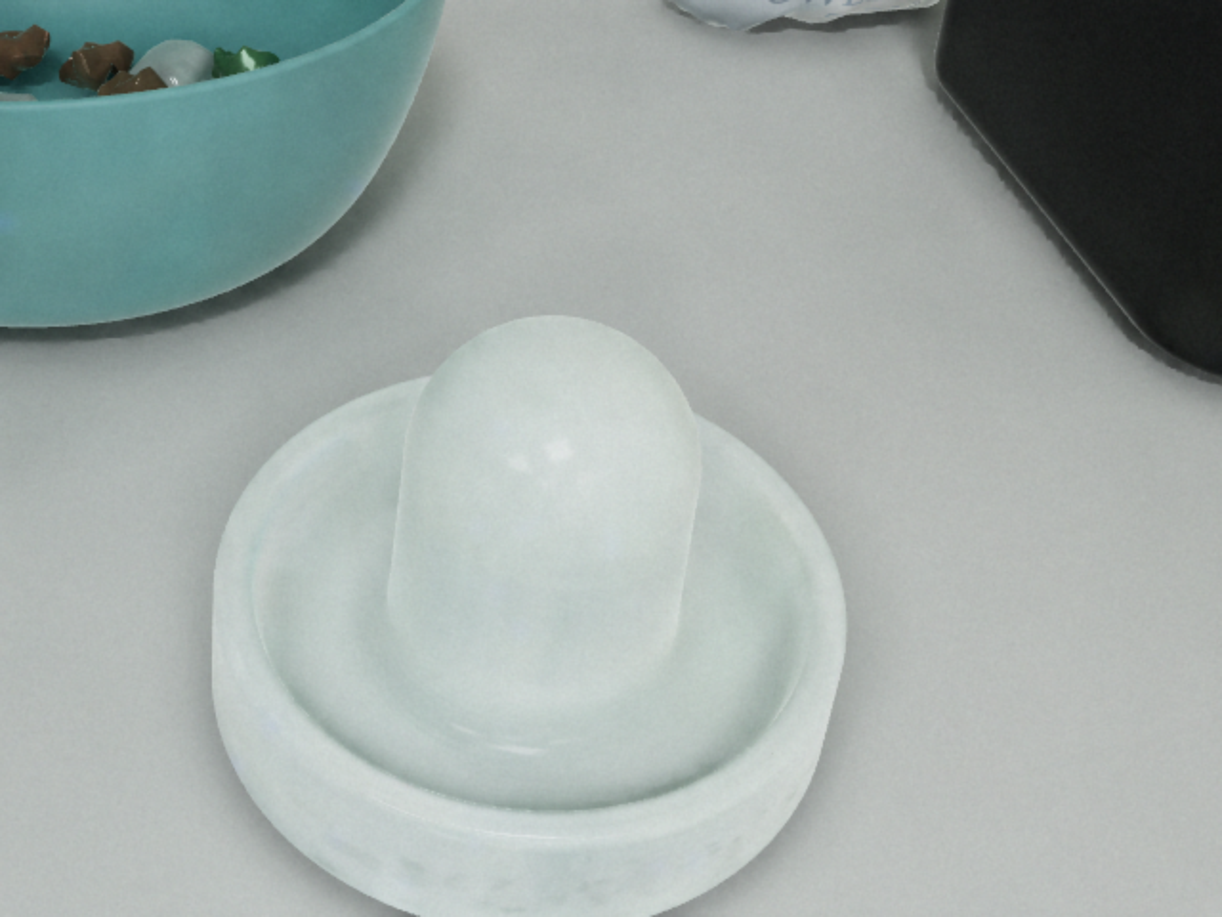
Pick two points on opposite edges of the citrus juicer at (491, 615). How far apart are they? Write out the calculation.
Physical size ≈ 10.0 cm
Edges: (304, 428), (742, 866)
Apparent size = sqrt((742 - 304)^2 + (866 - 428)^2) = 619 px
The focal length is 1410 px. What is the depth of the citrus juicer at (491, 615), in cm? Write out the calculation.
Distance = focal length * physical size / apparent size = 1410 * 10.0 / 619 = 22.8 cm
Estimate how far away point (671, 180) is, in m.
0.355
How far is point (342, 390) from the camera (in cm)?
28.1
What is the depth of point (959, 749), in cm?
23.5
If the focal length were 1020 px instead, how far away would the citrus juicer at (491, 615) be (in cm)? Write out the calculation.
Distance = focal length * physical size / apparent size = 1020 * 10.0 / 619 = 16.5 cm
